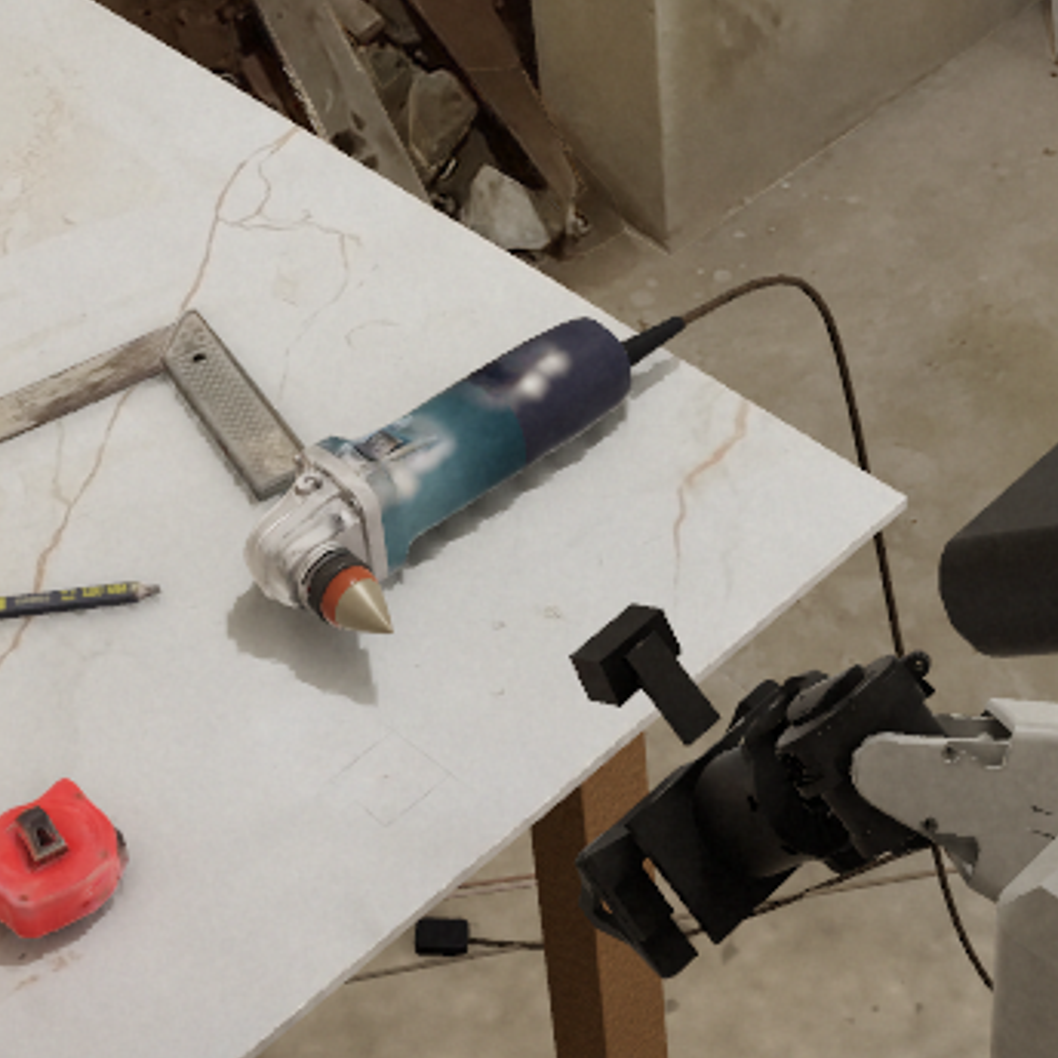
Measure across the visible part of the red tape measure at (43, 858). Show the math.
Actual size ≈ 7.0 cm
Endpoints: (13, 806), (78, 919)
Size in pixels = sqrt((78 - 13)^2 + (919 - 806)^2) = 130 px
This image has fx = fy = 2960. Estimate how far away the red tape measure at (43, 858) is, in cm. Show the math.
Distance = focal length * actual size / size in pixels = 2960 * 7.0 / 130 = 159.4 cm
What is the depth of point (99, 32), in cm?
213.0
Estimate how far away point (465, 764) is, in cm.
158.2
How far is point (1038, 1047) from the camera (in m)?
0.709
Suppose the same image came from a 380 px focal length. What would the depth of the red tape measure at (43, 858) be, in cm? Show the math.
Distance = focal length * actual size / size in pixels = 380 * 7.0 / 130 = 20.5 cm
